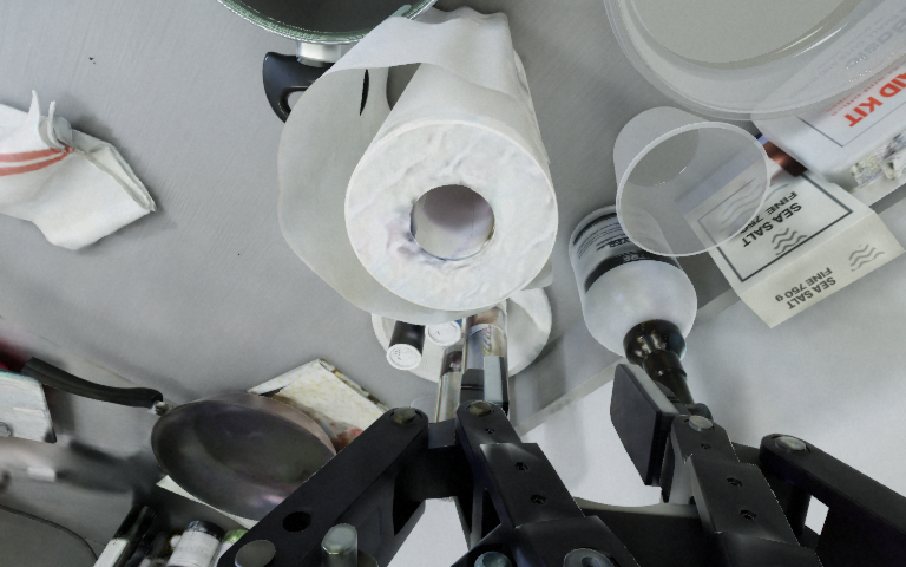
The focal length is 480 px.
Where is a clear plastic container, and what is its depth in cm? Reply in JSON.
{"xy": [671, 155], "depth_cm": 48.3}
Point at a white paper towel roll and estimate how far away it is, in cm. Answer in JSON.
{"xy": [396, 232], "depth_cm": 23.7}
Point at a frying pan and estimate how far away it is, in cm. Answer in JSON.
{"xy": [224, 456], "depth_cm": 84.2}
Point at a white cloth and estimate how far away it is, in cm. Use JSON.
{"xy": [71, 202], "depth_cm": 55.3}
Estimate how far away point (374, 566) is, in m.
0.079
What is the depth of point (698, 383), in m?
0.443
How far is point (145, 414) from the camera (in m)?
0.799
